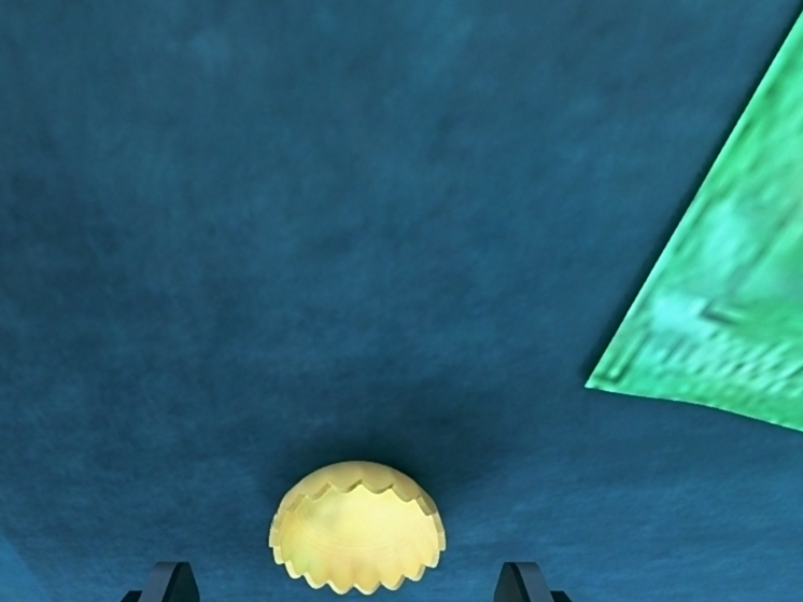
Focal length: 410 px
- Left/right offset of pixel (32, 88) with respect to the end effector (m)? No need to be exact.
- Roughly 0.06 m left for pixel (32, 88).
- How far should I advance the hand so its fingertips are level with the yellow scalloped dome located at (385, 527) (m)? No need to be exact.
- Close to 0.02 m.
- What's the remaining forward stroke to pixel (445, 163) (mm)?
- Roughly 26 mm ahead of the tips.
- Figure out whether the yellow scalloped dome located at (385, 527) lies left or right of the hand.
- Right!
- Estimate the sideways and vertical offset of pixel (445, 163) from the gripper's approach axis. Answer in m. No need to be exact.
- Move the gripper 0.02 m right and 0.09 m up.
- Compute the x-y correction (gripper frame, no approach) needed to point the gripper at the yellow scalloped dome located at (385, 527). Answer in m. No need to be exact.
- You'd move 0.01 m right and 0.01 m down.
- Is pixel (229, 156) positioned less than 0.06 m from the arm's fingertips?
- nope
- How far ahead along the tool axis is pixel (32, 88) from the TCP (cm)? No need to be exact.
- Roughly 3 cm.
